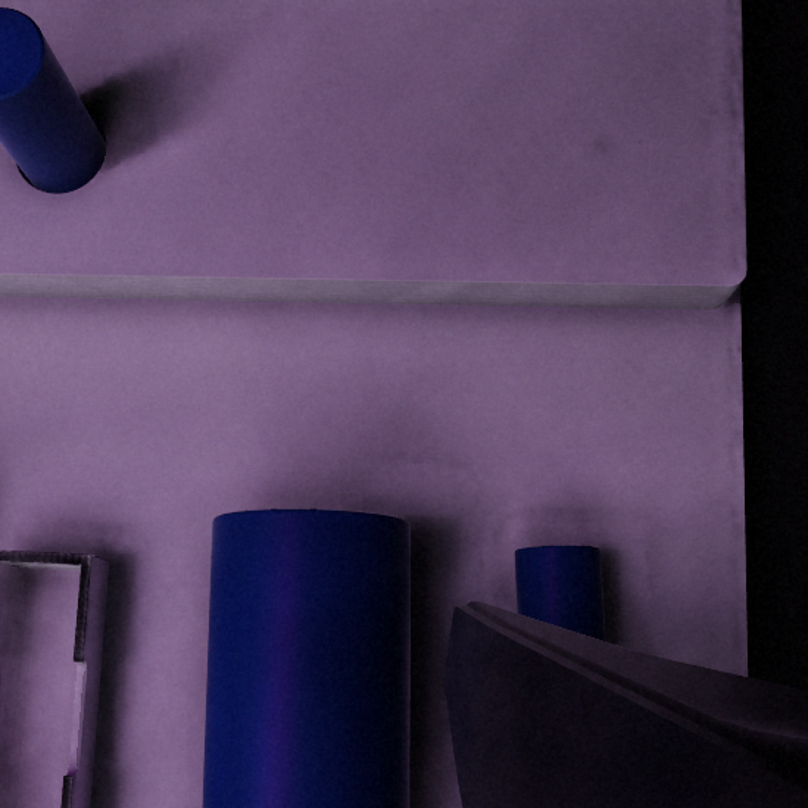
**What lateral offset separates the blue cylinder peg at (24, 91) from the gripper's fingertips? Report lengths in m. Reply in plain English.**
Something like 0.032m left.

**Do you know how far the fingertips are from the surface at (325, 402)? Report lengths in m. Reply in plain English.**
Around 0.105m to the surface at (325, 402).

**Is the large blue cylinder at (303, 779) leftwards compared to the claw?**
no

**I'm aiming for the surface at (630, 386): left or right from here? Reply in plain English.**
Confirmed: right.

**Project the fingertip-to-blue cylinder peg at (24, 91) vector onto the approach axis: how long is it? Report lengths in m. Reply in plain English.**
Around 0.097m forward.

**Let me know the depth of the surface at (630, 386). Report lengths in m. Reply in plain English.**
It's about 0.217m away.

